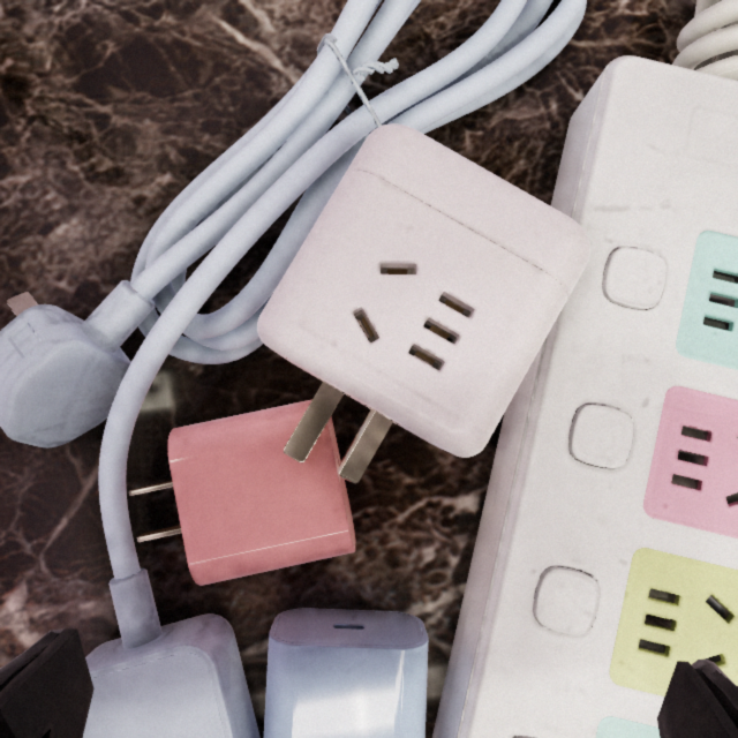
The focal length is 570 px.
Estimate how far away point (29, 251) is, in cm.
17.6
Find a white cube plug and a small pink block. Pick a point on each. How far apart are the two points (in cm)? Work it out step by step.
White cube plug: pixel (479, 284), depth ≈ 11.9 cm
Small pink block: pixel (293, 512), depth ≈ 14.5 cm
Difference across the image ≈ 6.9 cm
Depth difference = 14.5 - 11.9 = 2.6 cm
Total distance = √(difference across the image² + depth difference²) = √(6.9² + 2.6²) = 7.4 cm
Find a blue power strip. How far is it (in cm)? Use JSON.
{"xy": [67, 400], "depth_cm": 15.0}
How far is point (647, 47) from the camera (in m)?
0.184
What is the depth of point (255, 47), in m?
0.182
